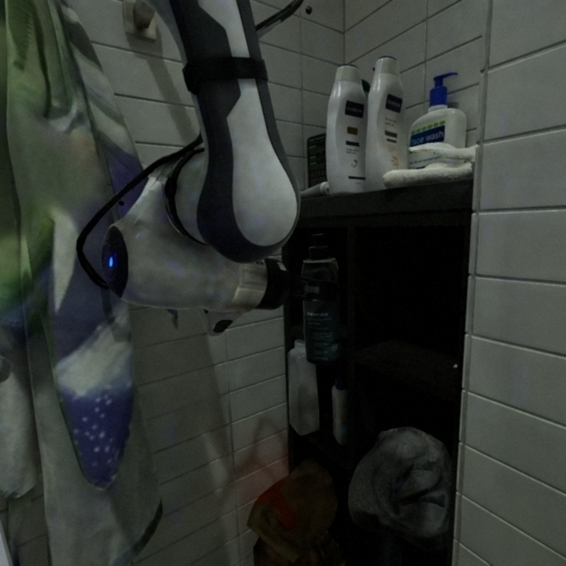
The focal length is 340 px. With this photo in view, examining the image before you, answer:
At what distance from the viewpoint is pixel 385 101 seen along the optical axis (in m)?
0.58

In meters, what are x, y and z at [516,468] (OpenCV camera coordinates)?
(0.271, 0.214, 0.399)

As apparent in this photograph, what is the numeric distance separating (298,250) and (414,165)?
0.968 ft

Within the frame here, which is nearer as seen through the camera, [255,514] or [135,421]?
[135,421]

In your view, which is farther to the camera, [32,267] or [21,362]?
[21,362]

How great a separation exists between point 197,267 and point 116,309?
0.15 meters

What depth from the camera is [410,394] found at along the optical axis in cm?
75.9

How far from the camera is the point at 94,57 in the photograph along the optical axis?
487 millimetres

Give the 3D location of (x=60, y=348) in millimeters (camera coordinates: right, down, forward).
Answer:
(-263, 78, 409)

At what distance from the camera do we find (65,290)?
0.41 metres

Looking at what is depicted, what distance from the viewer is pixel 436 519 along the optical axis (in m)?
0.53

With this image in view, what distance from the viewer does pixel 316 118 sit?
0.81 meters

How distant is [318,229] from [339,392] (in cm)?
37.1

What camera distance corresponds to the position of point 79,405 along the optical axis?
41.0 cm

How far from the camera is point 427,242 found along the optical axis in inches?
27.75

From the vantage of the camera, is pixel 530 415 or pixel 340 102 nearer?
pixel 530 415

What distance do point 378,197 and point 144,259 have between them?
0.38m
